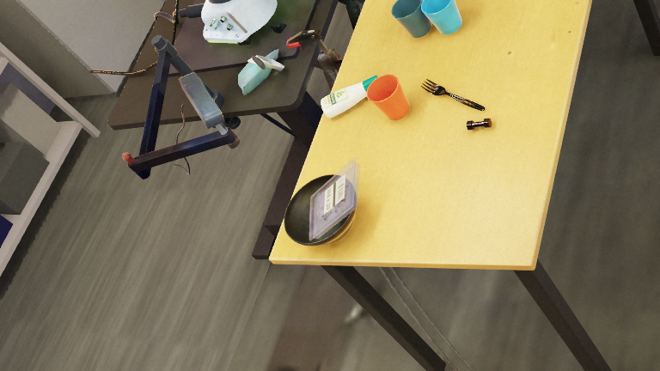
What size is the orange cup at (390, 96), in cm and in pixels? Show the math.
True size ≈ 10.4 cm
Opposite edges: (373, 79), (407, 113)
Size in pixels = sqrt((407 - 373)^2 + (113 - 79)^2) = 48 px
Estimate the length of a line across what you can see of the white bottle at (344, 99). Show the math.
True size ≈ 10.8 cm
Opposite edges: (323, 110), (364, 89)
Size in pixels = sqrt((364 - 323)^2 + (110 - 89)^2) = 46 px
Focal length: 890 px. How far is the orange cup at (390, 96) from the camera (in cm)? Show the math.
Depth = focal length * true size / size in pixels = 890 * 10.4 / 48 = 192.8 cm
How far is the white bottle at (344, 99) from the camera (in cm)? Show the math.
Depth = focal length * true size / size in pixels = 890 * 10.8 / 46 = 209.0 cm
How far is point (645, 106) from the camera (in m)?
2.601
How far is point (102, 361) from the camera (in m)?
3.140
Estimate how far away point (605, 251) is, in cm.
240.1
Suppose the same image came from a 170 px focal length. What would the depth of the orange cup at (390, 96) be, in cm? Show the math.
Depth = focal length * true size / size in pixels = 170 * 10.4 / 48 = 36.8 cm
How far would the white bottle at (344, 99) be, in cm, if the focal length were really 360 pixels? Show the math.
Depth = focal length * true size / size in pixels = 360 * 10.8 / 46 = 84.5 cm
